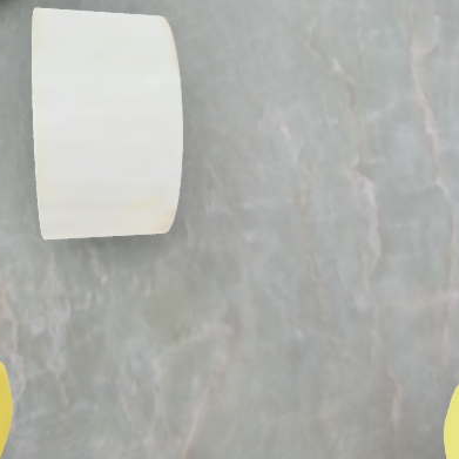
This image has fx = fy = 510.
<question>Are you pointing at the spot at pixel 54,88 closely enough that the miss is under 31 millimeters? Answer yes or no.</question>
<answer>No.</answer>
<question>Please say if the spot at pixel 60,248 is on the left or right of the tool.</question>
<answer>Left.</answer>
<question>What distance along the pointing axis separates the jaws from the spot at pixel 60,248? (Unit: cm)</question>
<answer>8.6 centimeters.</answer>
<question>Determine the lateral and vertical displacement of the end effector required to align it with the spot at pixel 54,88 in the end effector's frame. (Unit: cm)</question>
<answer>Left 4.2 centimeters; up 4.5 centimeters.</answer>
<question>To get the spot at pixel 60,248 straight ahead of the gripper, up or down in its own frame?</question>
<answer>Down.</answer>
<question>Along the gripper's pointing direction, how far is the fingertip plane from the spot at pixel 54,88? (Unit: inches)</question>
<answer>1.9 inches.</answer>
